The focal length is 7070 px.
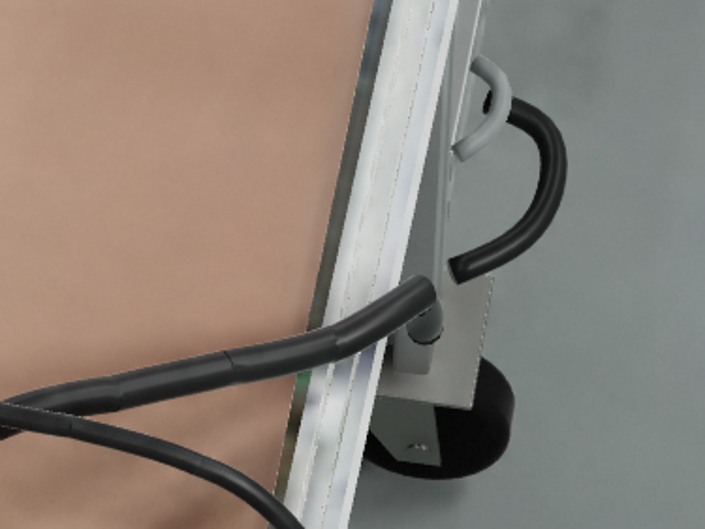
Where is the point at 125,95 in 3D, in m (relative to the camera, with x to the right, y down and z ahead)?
(-0.065, -0.049, 2.033)

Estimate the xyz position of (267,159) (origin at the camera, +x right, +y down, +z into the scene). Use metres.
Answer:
(-0.024, -0.030, 2.021)

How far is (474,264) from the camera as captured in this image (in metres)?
2.119

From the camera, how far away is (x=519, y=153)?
115.61 inches

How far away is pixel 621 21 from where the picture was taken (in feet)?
9.763

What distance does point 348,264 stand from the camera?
6.587 feet

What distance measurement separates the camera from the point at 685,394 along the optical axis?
2871 mm

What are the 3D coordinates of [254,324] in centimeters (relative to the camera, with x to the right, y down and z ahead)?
(-2.8, 1.7, 198.9)

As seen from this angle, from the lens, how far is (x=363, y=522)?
111.54 inches

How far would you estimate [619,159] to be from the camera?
9.633 feet

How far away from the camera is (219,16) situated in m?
2.050

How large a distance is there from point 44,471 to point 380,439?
85.4cm

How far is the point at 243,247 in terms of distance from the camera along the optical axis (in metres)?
2.004
